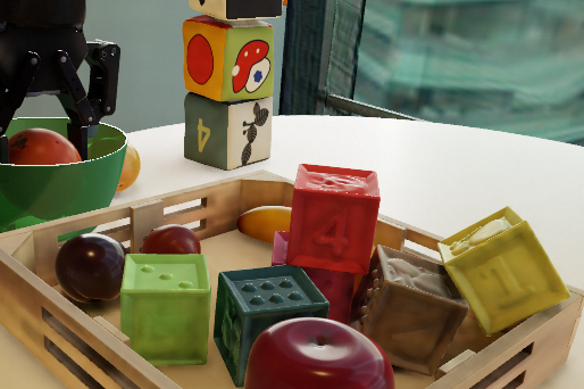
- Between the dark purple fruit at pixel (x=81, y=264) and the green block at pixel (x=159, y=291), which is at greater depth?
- the dark purple fruit
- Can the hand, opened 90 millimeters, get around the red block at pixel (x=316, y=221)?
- yes
